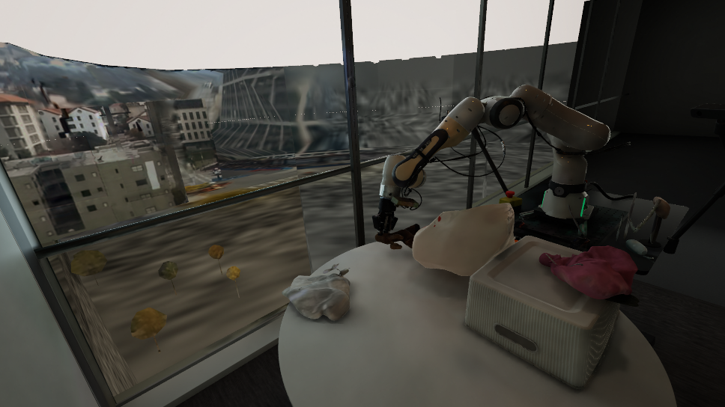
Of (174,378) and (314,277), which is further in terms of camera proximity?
(174,378)

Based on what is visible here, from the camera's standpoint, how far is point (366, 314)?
0.936 m

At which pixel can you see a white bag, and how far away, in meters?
(487, 226), 0.879 meters

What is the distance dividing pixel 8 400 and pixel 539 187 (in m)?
2.134

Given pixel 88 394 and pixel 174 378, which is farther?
pixel 174 378

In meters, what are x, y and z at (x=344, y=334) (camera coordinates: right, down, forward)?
(-0.053, 0.374, 0.865)

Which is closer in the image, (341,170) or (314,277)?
(314,277)

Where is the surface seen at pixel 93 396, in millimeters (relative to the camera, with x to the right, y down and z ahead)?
(-1030, 743, 1143)

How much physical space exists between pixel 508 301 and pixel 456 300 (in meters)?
0.250

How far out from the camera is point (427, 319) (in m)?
0.903

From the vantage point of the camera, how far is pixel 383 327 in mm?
883

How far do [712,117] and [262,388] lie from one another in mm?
2063

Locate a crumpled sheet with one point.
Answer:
(312, 300)

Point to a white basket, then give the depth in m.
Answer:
(502, 291), 0.760 m

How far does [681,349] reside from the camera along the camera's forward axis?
1693mm

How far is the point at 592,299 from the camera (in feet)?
2.351

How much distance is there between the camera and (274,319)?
6.519 feet

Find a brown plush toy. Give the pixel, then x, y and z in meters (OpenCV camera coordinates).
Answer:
[403, 236], at (0.165, 0.137, 1.238)

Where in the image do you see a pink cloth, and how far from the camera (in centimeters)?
(614,265), 77.0 centimeters

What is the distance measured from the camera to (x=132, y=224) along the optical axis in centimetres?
124.0

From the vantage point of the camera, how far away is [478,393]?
0.682 m

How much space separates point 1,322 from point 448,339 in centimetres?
105.7
